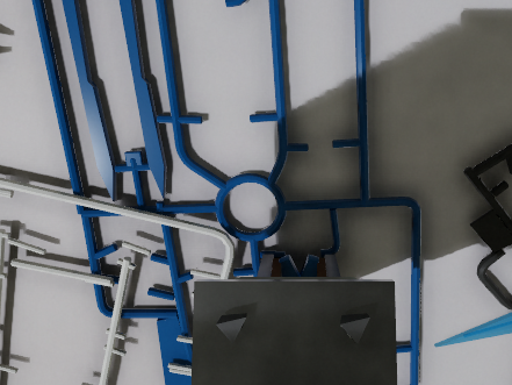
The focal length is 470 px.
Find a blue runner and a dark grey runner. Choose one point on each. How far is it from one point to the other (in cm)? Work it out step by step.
Blue runner: at (132, 35), depth: about 14.6 cm
Dark grey runner: at (497, 232), depth: about 16.5 cm
Offset across the image: about 13.7 cm
Depth offset = 16.5 - 14.6 = 1.9 cm
Distance = sqrt(offset across the image^2 + depth offset^2) = sqrt(13.7^2 + 1.9^2) = 13.8 cm
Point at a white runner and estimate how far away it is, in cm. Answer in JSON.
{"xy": [101, 205], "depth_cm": 15.8}
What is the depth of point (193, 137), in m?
0.159
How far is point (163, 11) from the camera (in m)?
0.144
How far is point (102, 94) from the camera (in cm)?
15.5
